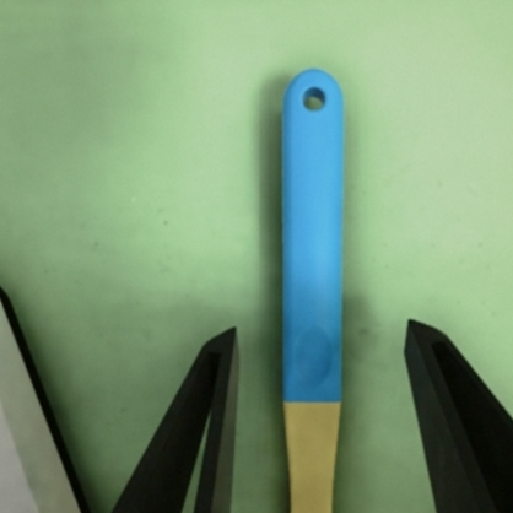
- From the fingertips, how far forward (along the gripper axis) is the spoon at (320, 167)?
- 0.019 meters ahead.
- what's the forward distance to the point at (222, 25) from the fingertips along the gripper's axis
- Roughly 0.056 meters ahead of the tips.
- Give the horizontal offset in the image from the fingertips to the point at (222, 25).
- Best guess: 0.024 meters left.
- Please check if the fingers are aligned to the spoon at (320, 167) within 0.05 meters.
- Yes
